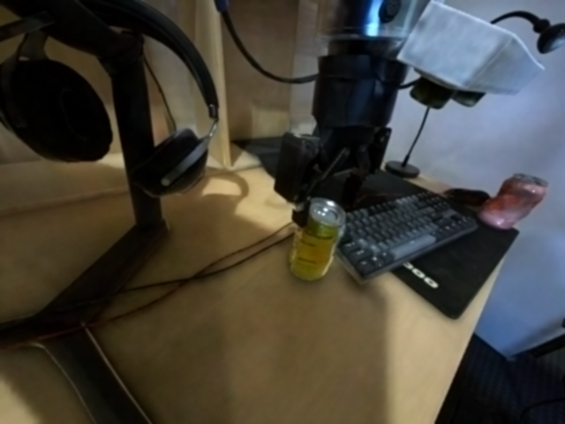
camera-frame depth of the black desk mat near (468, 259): 36.6 cm
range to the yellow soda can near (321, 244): 24.5 cm
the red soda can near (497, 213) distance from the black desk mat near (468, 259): 18.6 cm
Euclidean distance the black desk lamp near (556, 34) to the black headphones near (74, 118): 64.7 cm
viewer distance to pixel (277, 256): 33.3 cm
